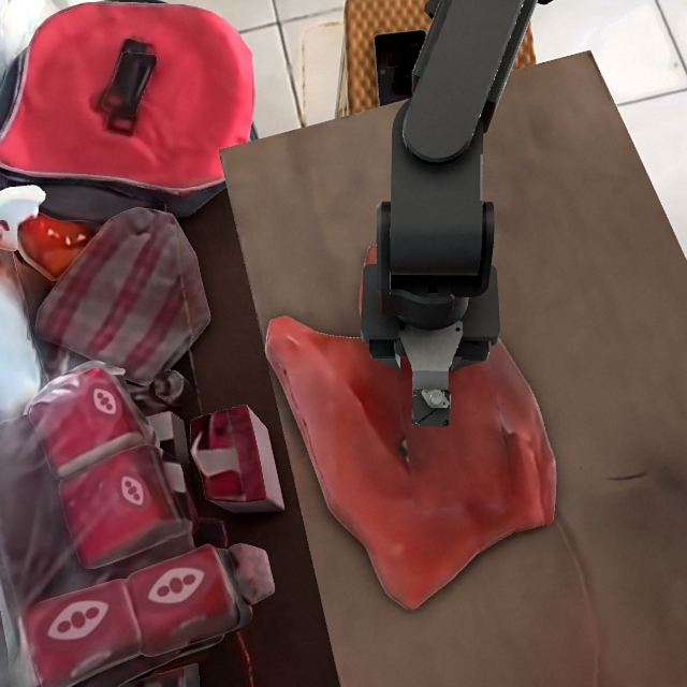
1. How far from the camera would you say the surface at (384, 121) is? [m]
0.771 meters
2. Could you estimate how far the dark red box at (233, 464) is from the camera? [m]
0.859 meters
3. Calculate the distance from the dark red box at (233, 464) to the surface at (76, 526). [m]
0.179 meters
4. Does the surface at (82, 113) or the surface at (340, 128) sit farther from the camera?
the surface at (82, 113)
5. am i right that the surface at (116, 193) is further from camera than the surface at (76, 526)
yes
6. Compare the depth of the surface at (477, 392) and the surface at (192, 28); which is closer to the camera?
the surface at (477, 392)
